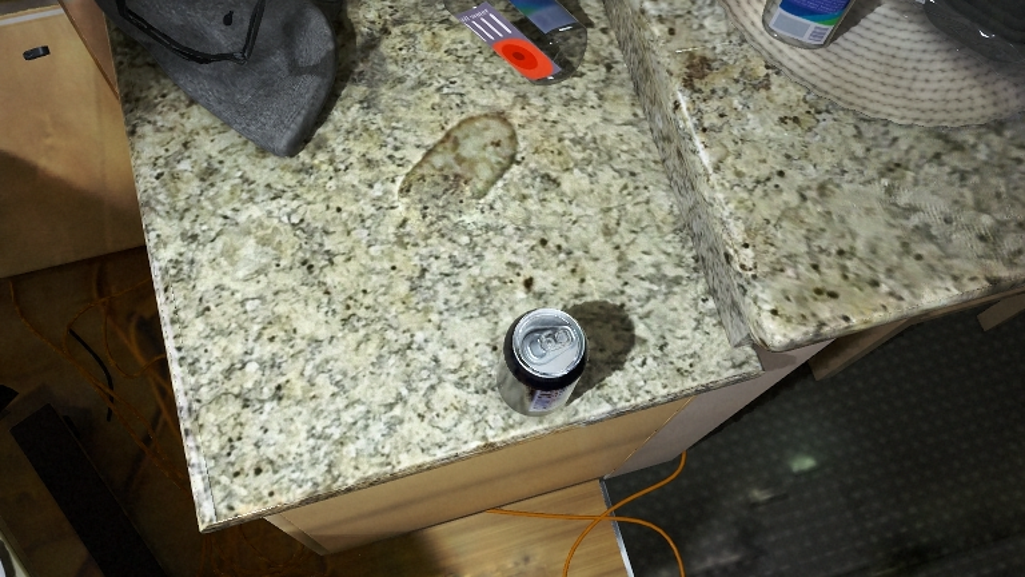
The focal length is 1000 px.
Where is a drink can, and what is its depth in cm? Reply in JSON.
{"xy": [538, 337], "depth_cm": 75.4}
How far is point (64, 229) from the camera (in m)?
1.533
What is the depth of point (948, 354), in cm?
181.3
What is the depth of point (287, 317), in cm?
86.7
